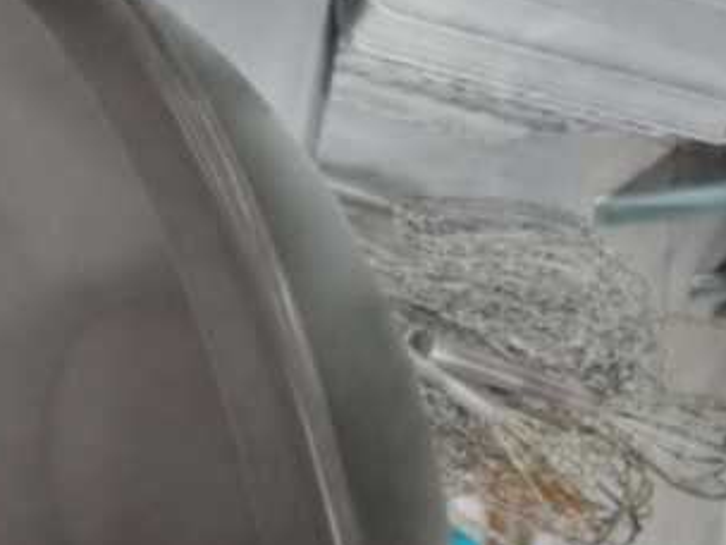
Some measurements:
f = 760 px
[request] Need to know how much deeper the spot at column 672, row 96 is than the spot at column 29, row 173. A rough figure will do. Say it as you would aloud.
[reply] nineteen centimetres
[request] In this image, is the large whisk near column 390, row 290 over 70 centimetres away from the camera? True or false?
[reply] false
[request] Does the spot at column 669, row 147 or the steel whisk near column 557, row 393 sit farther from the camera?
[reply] the spot at column 669, row 147
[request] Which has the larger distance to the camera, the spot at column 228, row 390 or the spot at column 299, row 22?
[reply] the spot at column 299, row 22
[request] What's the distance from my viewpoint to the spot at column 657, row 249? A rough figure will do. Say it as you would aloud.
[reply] one hundred eighty centimetres
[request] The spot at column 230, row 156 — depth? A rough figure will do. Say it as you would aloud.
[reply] eight centimetres
